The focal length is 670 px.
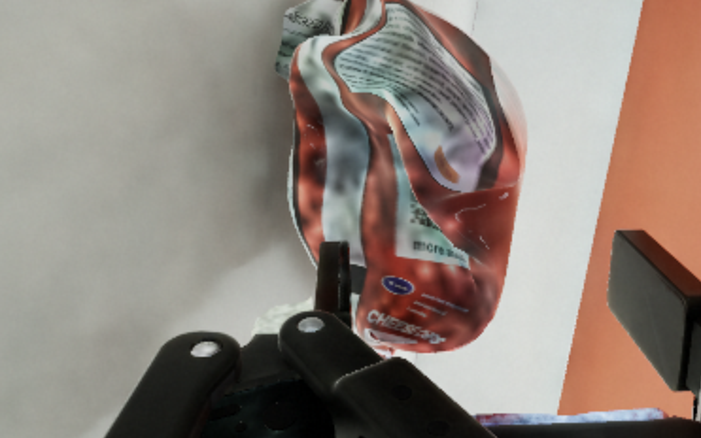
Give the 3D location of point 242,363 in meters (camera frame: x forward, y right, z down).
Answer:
(0.116, -0.019, 0.025)

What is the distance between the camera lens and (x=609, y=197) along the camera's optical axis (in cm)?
44.9

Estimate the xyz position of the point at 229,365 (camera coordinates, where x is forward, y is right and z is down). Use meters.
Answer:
(0.110, -0.020, 0.024)

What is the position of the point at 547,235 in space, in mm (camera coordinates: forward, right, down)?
(449, 132, 10)

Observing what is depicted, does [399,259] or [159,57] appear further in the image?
[399,259]

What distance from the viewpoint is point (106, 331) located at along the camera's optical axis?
12.3 cm

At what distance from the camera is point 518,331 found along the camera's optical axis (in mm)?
464

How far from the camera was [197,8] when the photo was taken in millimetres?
129

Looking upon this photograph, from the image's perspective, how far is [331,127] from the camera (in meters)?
0.166

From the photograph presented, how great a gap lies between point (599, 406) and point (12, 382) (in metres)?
0.443

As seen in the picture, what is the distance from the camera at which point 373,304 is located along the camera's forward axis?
16.8 cm

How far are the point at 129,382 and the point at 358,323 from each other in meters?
0.062

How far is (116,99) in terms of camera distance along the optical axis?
0.112 metres

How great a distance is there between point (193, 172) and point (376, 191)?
4.6 cm

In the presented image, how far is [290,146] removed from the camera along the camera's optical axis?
18.7 cm

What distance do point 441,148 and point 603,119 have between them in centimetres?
34.4

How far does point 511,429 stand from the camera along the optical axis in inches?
3.79

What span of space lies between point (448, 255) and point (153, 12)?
0.080 meters

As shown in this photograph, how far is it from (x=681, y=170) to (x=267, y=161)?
1.153ft
